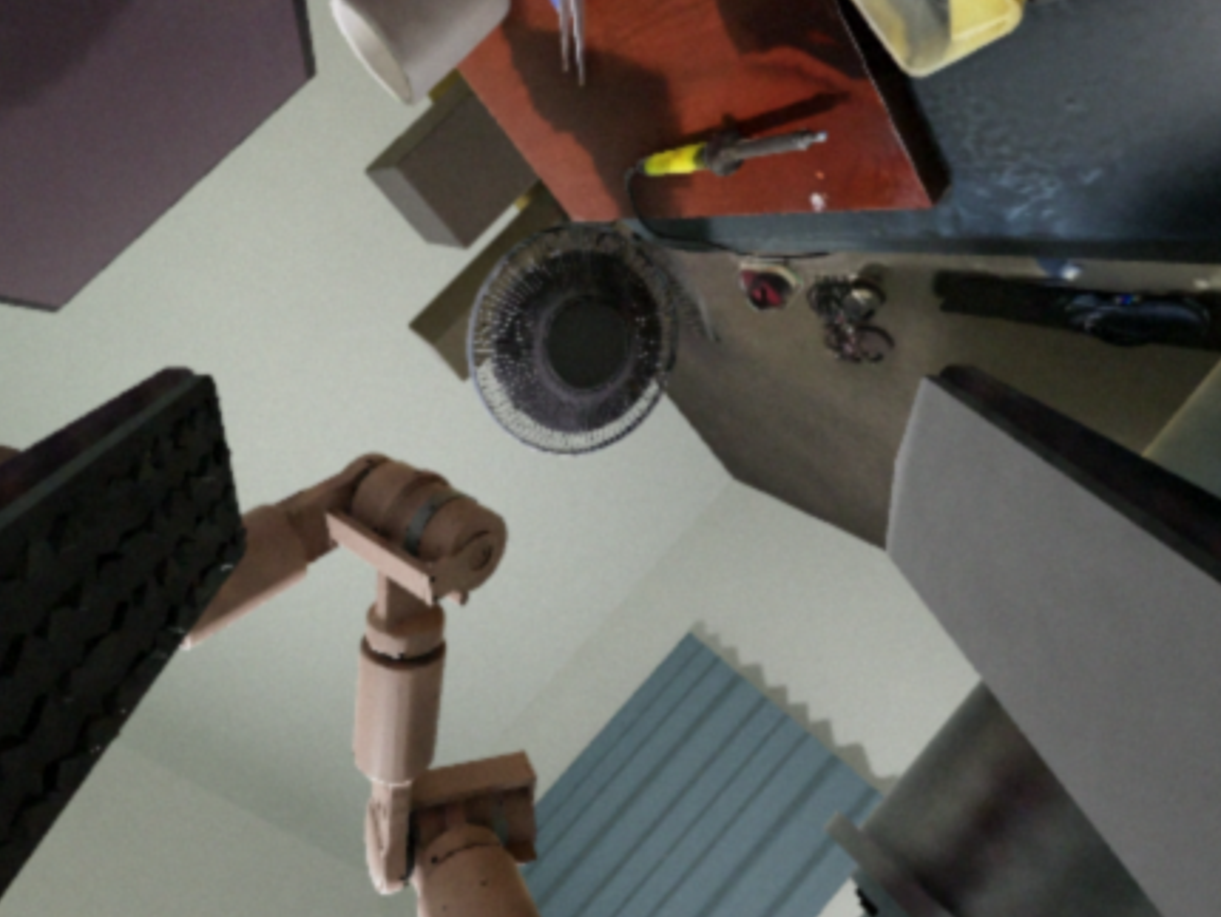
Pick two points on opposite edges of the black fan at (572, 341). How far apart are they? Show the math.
True span ≈ 37.4 cm
Edge pixels: (561, 224), (584, 454)
Span in pixels = sqrt((584 - 561)^2 + (454 - 224)^2) = 231 px
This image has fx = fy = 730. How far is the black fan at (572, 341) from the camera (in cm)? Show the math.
Depth = focal length * true span / span in pixels = 730 * 37.4 / 231 = 118.2 cm
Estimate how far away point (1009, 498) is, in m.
0.07
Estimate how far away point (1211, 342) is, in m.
1.19
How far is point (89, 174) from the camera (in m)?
0.49
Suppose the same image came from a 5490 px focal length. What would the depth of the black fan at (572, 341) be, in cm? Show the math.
Depth = focal length * true span / span in pixels = 5490 * 37.4 / 231 = 888.9 cm
